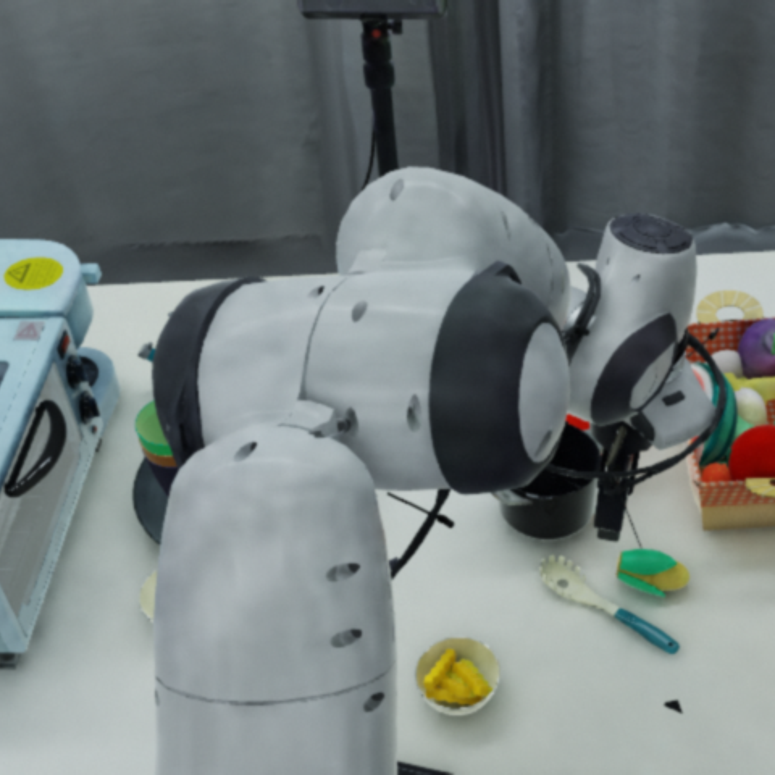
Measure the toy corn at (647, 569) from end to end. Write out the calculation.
Physical size ≈ 7.8 cm
Endpoints: (617, 559), (687, 583)
Size in the image = sqrt((687 - 617)^2 + (583 - 559)^2) = 74 px
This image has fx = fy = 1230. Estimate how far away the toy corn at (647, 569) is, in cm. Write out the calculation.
Depth = focal length * physical size / size in the image = 1230 * 7.8 / 74 = 129.6 cm
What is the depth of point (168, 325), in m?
0.63
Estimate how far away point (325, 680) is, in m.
0.53
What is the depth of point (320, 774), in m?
0.53
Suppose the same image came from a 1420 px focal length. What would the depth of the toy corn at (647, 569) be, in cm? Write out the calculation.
Depth = focal length * physical size / size in the image = 1420 * 7.8 / 74 = 149.7 cm
